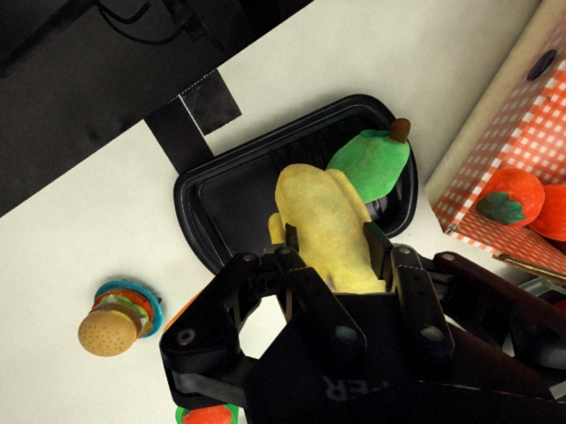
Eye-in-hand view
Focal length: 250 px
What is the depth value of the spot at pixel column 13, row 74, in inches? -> The spot at pixel column 13, row 74 sits about 40.2 in away.
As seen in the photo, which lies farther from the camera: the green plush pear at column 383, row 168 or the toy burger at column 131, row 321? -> The farther one is the toy burger.
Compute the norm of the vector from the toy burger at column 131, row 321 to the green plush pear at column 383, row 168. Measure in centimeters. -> It's about 33.6 cm.
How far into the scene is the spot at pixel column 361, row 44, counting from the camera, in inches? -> Its depth is about 9.4 in.
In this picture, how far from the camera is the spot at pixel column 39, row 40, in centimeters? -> It's about 23.6 cm away.
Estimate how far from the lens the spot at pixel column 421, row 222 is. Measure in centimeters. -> The camera is 29.0 cm from the spot at pixel column 421, row 222.
